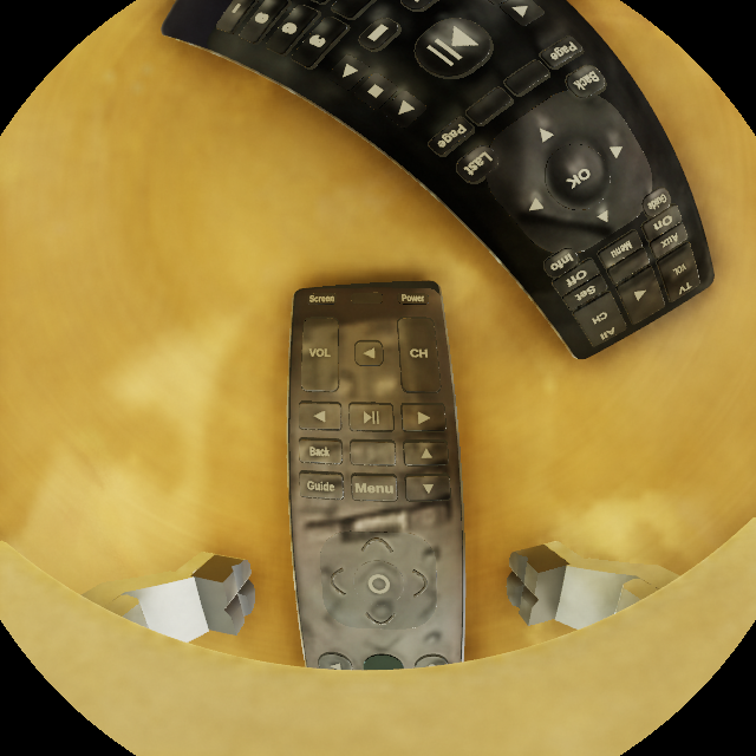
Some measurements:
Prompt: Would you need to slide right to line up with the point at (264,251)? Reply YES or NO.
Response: NO

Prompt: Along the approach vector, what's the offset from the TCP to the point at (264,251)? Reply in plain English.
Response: Around 0.7 cm to go.

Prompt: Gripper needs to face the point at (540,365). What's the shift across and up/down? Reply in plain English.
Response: You'd go 5.9 cm right and 6.5 cm up.

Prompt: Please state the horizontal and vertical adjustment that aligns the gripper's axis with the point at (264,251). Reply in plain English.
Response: Move 3.8 cm left and 10.0 cm up.

